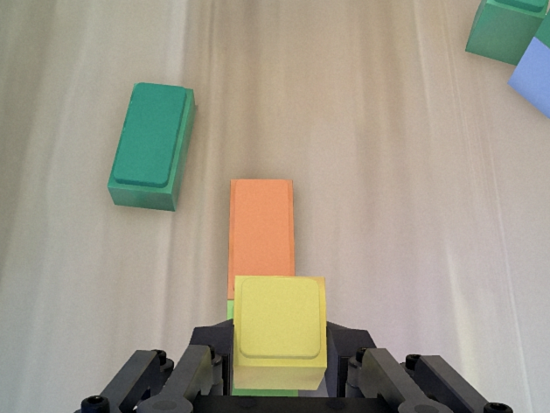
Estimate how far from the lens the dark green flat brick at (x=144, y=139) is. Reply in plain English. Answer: The camera is 30.9 cm from the dark green flat brick at (x=144, y=139).
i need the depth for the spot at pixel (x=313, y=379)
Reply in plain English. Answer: 22.2 cm.
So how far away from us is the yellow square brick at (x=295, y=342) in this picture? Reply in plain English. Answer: It's roughly 20.4 cm from the lens.
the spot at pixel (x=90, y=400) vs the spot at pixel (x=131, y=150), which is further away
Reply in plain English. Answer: The spot at pixel (x=131, y=150) sits farther back.
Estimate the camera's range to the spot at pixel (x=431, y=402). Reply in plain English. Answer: Estimated at 12.9 cm.
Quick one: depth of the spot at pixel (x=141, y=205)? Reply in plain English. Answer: Close to 31.5 cm.
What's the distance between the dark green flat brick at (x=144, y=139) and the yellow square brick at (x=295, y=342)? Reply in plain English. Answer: That's roughly 14.8 cm.
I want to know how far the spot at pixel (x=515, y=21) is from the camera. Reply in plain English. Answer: I'd estimate 34.3 cm.
